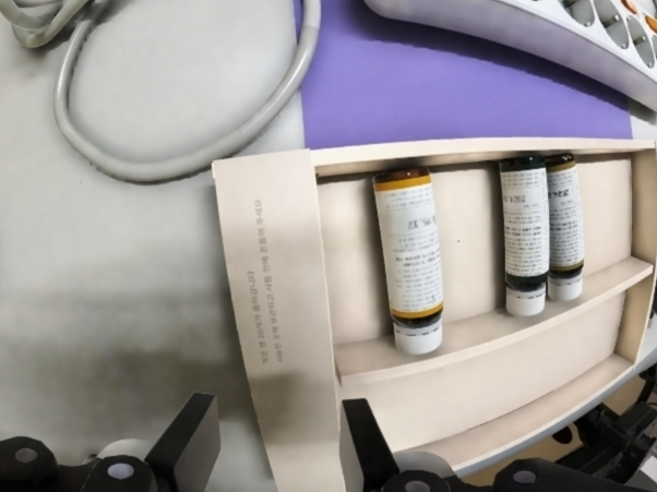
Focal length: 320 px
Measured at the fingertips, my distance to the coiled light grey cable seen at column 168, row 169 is 10.7 centimeters.
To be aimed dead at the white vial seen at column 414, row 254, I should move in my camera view up.
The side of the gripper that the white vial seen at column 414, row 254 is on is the right.
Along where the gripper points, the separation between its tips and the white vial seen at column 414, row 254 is 3.1 centimeters.
